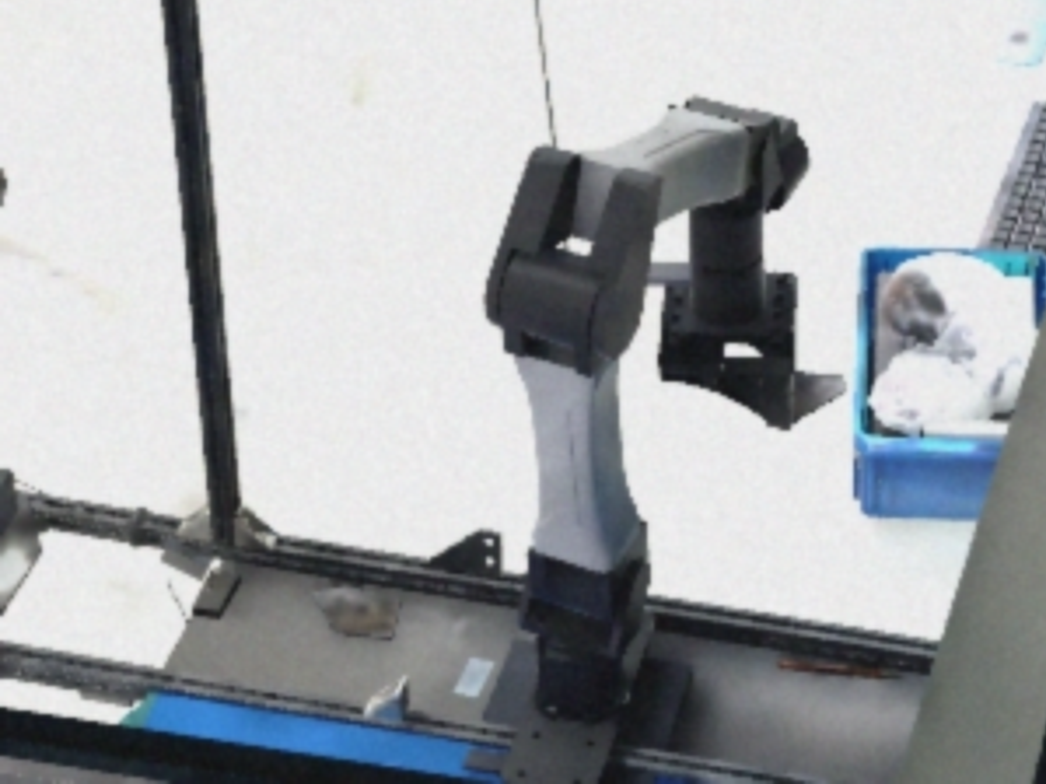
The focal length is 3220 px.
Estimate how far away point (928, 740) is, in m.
1.000
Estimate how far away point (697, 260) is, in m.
2.411
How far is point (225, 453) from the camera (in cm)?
246.5
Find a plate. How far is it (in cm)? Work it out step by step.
Pixel: (365, 607)
Edge pixels: (318, 608), (398, 617)
Size in the image = √((398 - 318)² + (617 - 608)²) = 81 px
Actual size ≈ 6.3 cm
Distance from the camera = focal length · actual size / size in the image = 3220 · 6.3 / 81 = 250.4 cm
